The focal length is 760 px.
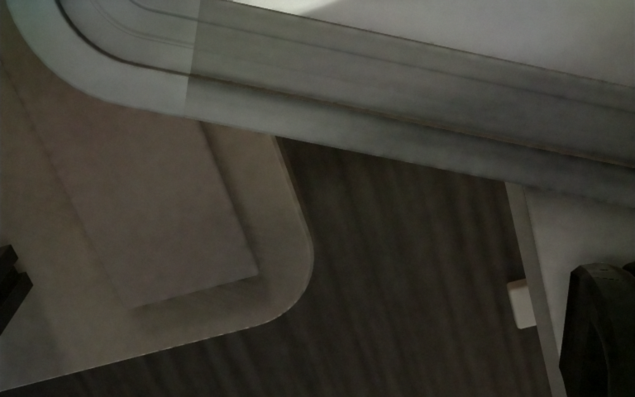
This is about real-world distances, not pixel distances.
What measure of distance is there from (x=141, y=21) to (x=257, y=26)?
1.6 cm

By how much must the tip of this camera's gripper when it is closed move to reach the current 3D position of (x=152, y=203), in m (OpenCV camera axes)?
(-0.138, -0.016, 0.298)

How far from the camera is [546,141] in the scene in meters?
0.108

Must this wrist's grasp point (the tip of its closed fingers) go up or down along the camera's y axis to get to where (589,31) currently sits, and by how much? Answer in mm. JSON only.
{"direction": "up", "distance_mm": 41}

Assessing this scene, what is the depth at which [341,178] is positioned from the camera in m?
0.947

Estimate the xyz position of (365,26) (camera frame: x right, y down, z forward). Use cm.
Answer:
(0.7, -2.3, 10.2)

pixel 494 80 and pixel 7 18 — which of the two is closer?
pixel 494 80

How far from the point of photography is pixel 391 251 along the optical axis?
99.1 cm

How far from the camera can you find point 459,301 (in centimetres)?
102.3

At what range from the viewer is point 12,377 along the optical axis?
487 mm

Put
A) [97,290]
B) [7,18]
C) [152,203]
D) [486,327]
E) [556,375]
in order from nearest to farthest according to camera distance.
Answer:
[556,375] < [7,18] < [152,203] < [97,290] < [486,327]

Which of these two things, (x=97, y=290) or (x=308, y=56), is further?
(x=97, y=290)

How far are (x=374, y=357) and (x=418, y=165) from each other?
295 millimetres

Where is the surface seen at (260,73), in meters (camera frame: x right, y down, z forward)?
(-0.008, -0.017, 0.104)

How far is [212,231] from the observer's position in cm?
42.6

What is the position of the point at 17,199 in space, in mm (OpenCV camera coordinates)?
(-171, 1, 432)

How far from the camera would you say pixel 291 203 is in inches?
16.98

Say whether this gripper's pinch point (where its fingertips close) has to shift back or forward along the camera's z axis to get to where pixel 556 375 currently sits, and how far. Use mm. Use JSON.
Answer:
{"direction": "forward", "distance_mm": 34}

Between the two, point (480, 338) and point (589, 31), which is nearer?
point (589, 31)

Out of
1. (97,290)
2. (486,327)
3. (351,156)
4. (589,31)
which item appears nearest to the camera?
(589,31)

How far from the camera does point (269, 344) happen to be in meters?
1.057

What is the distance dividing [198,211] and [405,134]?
324mm

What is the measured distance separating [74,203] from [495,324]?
2.441 ft

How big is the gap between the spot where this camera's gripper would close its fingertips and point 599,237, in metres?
0.016

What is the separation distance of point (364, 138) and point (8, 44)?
32.6 centimetres

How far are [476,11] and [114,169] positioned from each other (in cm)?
33.6

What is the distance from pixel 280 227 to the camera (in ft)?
1.438
